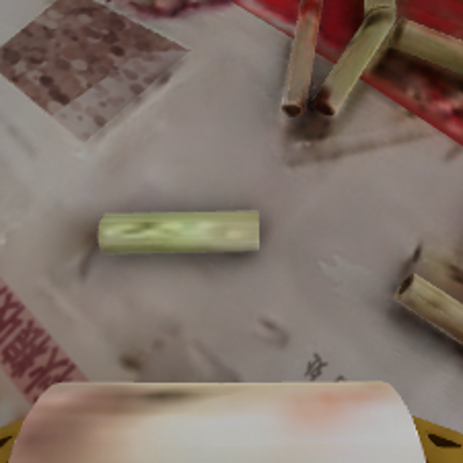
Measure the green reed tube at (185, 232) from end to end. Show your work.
True span ~ 6.7 cm
Edge pixels: (99, 234), (259, 231)
Span in the image = sqrt((259 - 99)**2 + (234 - 231)**2) = 160 px
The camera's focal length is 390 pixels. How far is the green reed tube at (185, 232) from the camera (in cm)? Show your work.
Depth = focal length * true span / span in the image = 390 * 6.7 / 160 = 16.3 cm
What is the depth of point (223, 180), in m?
0.189
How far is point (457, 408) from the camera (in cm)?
16.0
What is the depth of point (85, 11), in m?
0.217
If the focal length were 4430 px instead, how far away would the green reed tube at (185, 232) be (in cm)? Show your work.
Depth = focal length * true span / span in the image = 4430 * 6.7 / 160 = 185.5 cm
